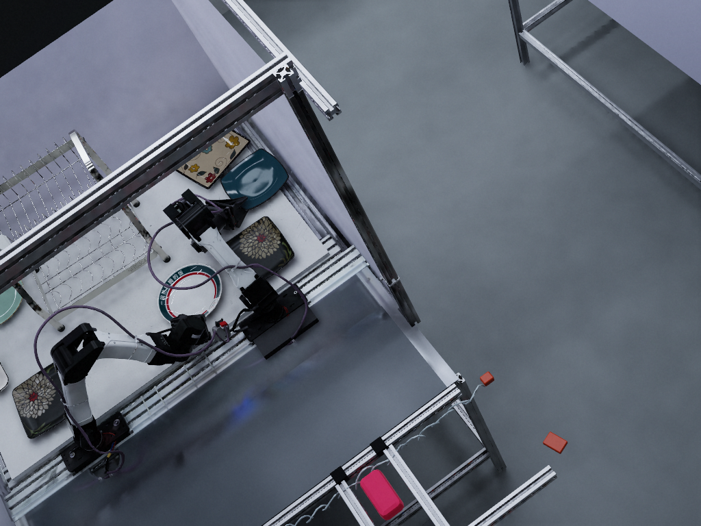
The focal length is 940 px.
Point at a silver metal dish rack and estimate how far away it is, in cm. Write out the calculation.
Position in the image: (21, 290)
Opposite edges: (32, 308), (145, 228)
Apparent size = √((145 − 32)² + (308 − 228)²) = 138 px
Actual size ≈ 40.2 cm
Distance = focal length × actual size ÷ apparent size = 940 × 40.2 ÷ 138 = 273.8 cm
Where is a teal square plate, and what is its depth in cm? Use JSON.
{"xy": [244, 179], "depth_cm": 293.4}
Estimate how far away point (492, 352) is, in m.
3.27
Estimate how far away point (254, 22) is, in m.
1.95
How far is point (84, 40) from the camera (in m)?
2.71
